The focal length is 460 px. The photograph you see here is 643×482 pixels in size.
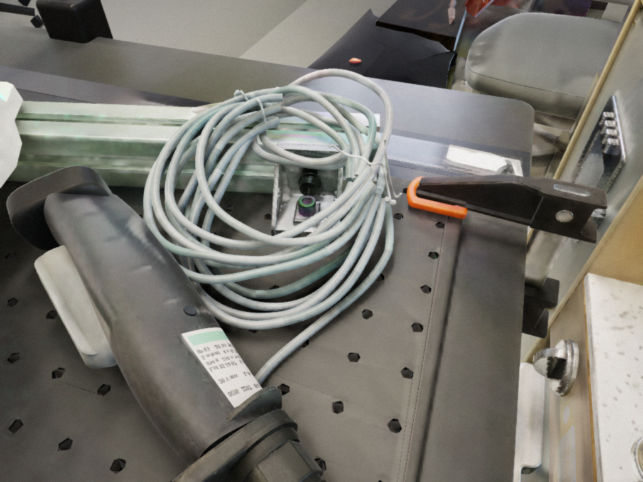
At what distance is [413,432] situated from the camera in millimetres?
188

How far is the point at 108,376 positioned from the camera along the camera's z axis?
20.7 cm

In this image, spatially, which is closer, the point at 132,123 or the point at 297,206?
the point at 297,206

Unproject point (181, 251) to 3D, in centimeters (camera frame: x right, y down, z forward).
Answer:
(-6.7, 0.5, 21.9)

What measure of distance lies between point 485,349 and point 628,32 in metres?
0.507

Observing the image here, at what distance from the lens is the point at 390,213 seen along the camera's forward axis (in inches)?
9.78

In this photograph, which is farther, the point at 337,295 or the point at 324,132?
the point at 324,132

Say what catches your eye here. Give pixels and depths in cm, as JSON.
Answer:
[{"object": "oven knob", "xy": [551, 369], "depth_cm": 44.1}]

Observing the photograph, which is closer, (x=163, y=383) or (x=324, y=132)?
(x=163, y=383)

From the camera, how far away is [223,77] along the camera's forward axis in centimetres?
42.8

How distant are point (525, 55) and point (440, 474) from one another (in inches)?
43.13

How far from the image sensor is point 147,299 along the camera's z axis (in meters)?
0.186

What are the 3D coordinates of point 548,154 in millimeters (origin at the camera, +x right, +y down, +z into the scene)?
(622, -236, 1248)

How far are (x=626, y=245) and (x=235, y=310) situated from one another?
376mm

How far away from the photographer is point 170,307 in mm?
188

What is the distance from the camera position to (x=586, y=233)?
0.253m

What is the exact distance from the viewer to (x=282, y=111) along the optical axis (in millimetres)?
263

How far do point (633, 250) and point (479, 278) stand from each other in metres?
0.253
